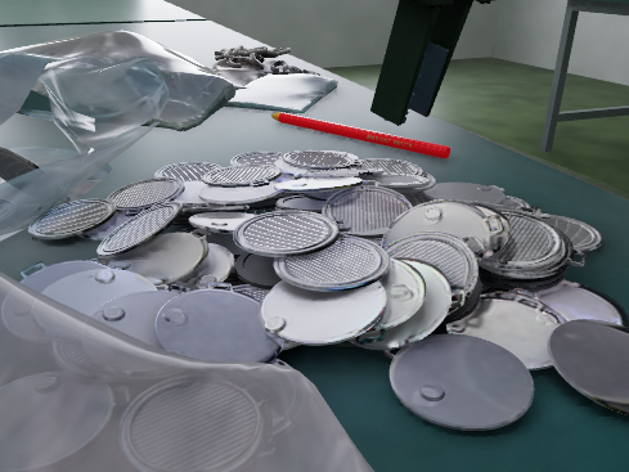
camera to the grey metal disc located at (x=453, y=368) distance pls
7.1 inches
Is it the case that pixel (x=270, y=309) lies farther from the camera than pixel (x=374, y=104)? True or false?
false
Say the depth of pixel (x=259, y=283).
8.7 inches
